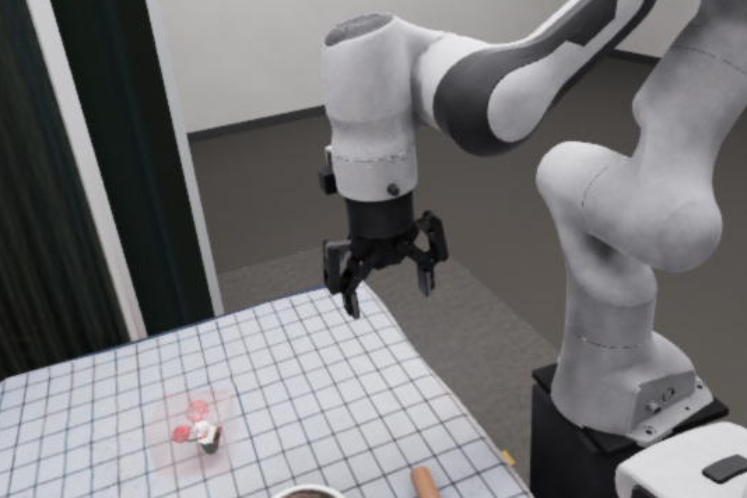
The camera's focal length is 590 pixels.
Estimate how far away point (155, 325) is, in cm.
148.1
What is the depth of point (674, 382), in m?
0.830
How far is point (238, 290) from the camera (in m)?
2.545
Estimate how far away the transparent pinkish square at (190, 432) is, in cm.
91.0
